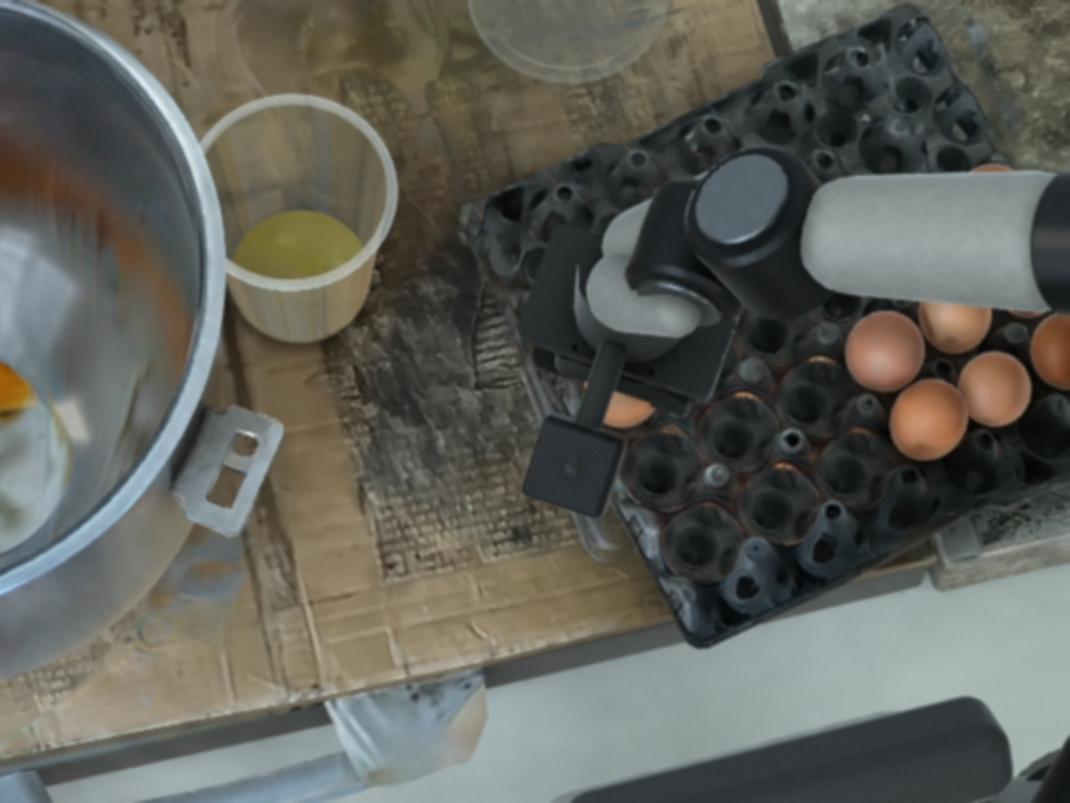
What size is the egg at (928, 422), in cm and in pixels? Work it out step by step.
Physical size ≈ 4.3 cm
Opposite edges: (928, 380), (928, 460)
Size in the image = 460 − 380 = 80 px
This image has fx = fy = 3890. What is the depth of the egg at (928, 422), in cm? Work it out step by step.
Depth = focal length × physical size ÷ size in the image = 3890 × 4.3 ÷ 80 = 209.1 cm
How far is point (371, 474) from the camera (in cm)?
208.9
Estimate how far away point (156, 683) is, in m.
2.050
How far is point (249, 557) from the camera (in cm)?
207.4
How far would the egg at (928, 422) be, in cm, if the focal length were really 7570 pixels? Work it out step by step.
Depth = focal length × physical size ÷ size in the image = 7570 × 4.3 ÷ 80 = 406.9 cm
